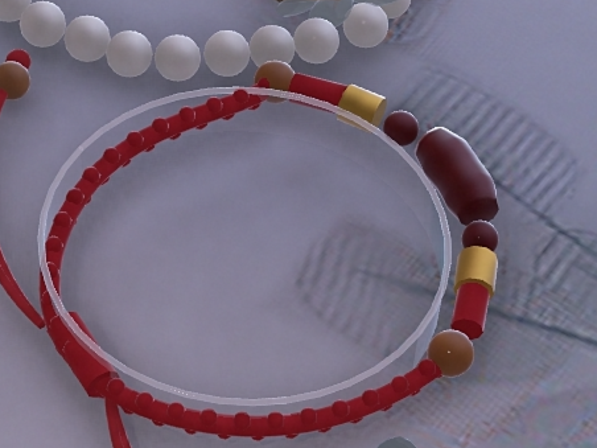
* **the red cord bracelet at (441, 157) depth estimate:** 357 mm
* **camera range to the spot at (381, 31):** 385 mm
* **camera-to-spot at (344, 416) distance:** 334 mm
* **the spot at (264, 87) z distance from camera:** 369 mm
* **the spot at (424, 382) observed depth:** 338 mm
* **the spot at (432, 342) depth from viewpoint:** 339 mm
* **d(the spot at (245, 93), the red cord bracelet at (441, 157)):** 32 mm
